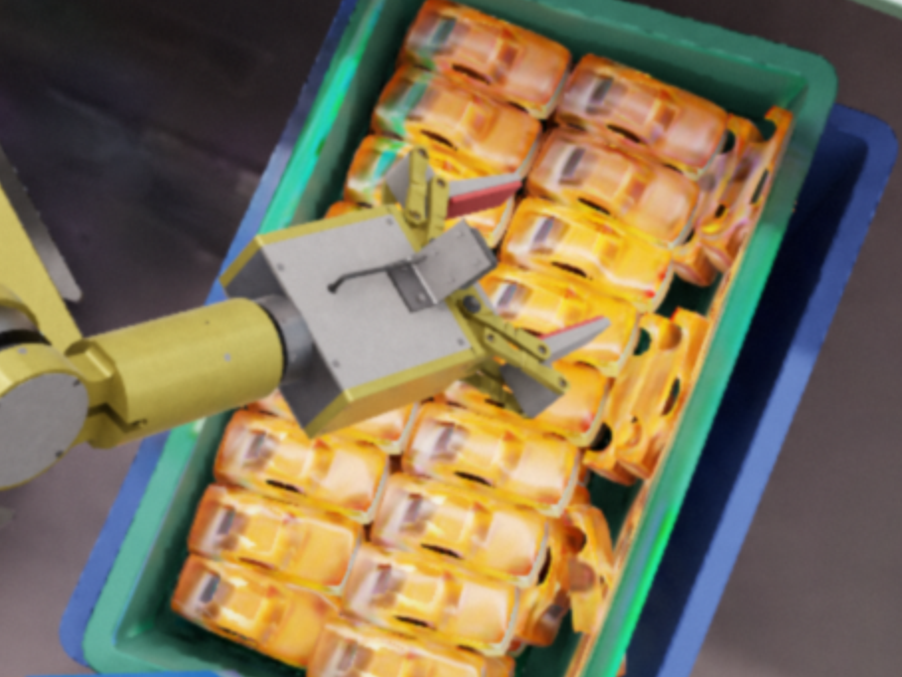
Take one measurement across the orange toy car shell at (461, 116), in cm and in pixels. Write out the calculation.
Real size ~ 5.3 cm
Edge pixels: (446, 154), (472, 89)
Size in the image = sqrt((472 - 446)**2 + (154 - 89)**2) = 70 px
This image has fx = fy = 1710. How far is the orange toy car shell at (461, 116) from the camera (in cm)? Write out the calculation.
Distance from the camera = focal length * real size / size in the image = 1710 * 5.3 / 70 = 129.5 cm
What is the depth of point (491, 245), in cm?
126.4
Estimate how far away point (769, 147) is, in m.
1.237
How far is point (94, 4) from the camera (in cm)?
181.1
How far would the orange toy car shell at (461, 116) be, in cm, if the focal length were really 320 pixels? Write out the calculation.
Distance from the camera = focal length * real size / size in the image = 320 * 5.3 / 70 = 24.2 cm
